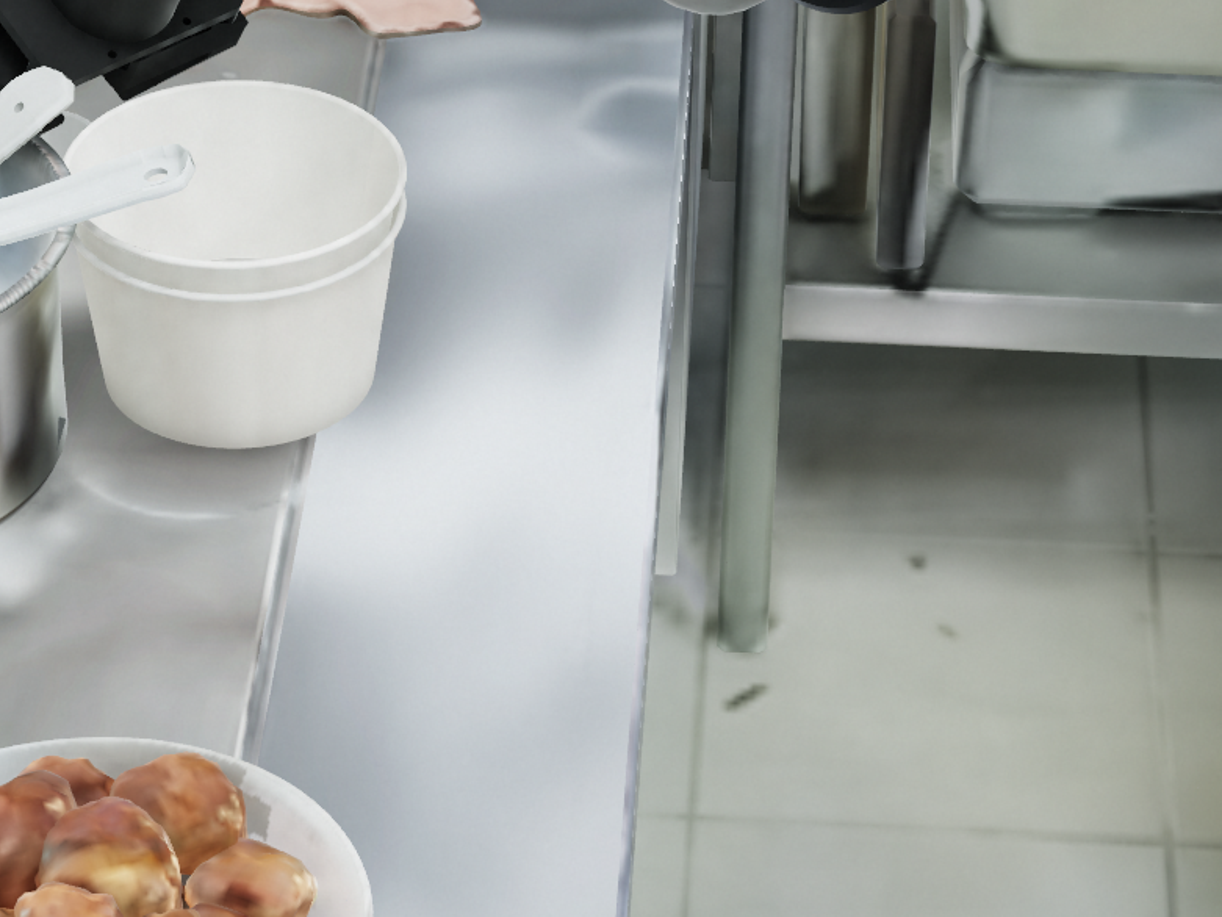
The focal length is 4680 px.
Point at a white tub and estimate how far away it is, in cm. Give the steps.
Position in the image: (212, 365)
Opposite edges: (97, 344), (383, 313)
Size in pixels = √((383 − 97)² + (344 − 313)²) = 288 px
Actual size ≈ 11.7 cm
Depth = focal length × actual size / size in pixels = 4680 × 11.7 / 288 = 190.1 cm
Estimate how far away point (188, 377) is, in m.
1.890
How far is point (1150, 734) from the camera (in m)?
3.058
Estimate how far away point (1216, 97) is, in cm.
296.6
